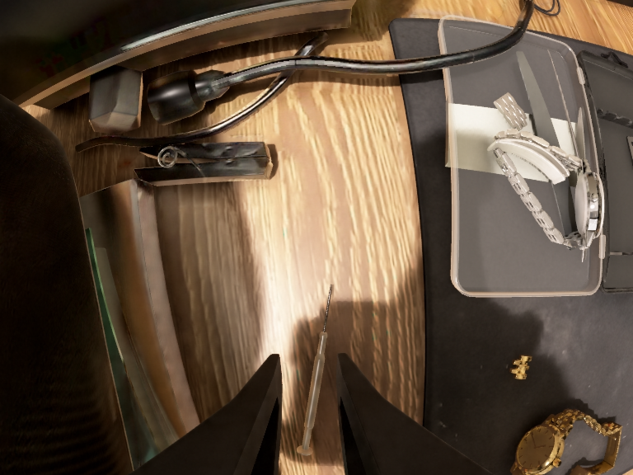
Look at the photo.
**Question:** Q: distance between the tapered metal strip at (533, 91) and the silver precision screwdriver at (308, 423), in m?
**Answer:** Best guess: 0.171m.

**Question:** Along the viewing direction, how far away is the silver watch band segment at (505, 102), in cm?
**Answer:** About 11.6cm.

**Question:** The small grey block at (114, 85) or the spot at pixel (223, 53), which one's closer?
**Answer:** Going with the small grey block at (114, 85).

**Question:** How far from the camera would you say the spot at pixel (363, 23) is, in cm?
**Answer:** It's about 13.2cm away.

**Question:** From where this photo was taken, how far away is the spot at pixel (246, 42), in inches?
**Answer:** It's 5.3in away.

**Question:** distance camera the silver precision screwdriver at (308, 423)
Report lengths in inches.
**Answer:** Looks like 4.7in.

